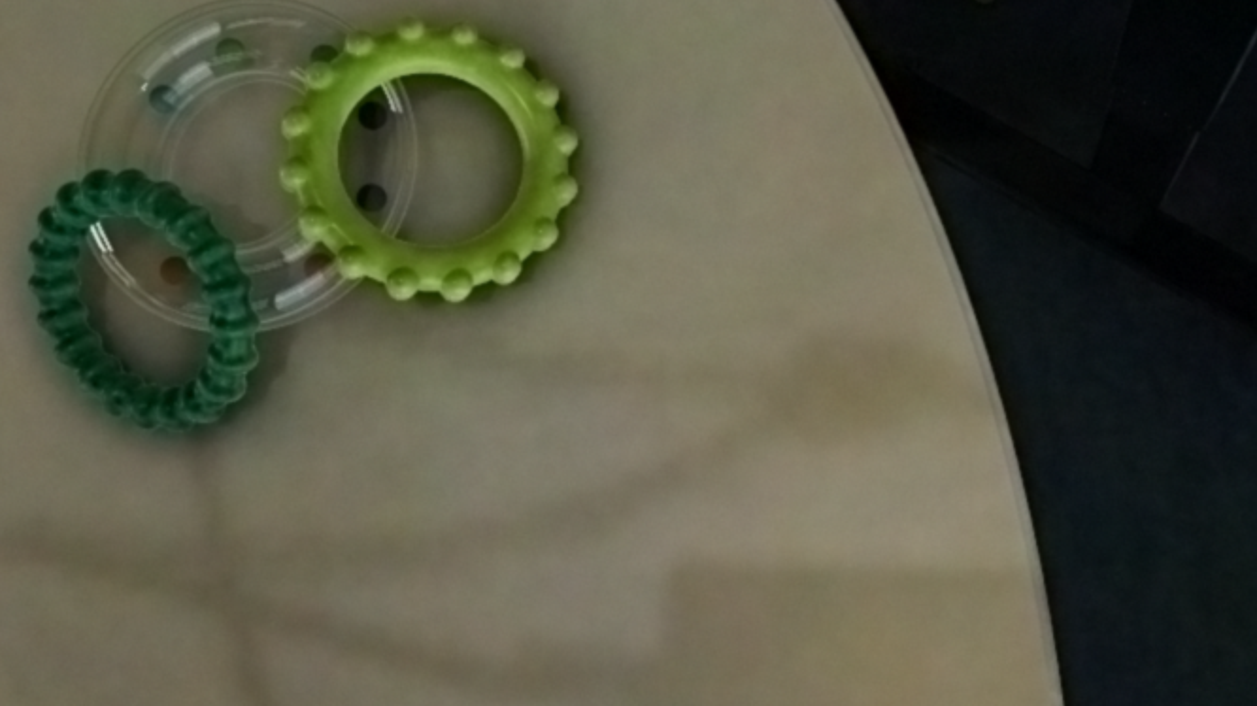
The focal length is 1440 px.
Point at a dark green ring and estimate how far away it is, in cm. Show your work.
Location: (212, 257)
Endpoints: (86, 175), (201, 422)
Apparent size = √((201 - 86)² + (422 - 175)²) = 272 px
Real size ≈ 6.1 cm
Depth = focal length × real size / apparent size = 1440 × 6.1 / 272 = 32.3 cm
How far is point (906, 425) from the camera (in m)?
0.327
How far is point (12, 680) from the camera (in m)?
0.340
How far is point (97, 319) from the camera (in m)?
0.356
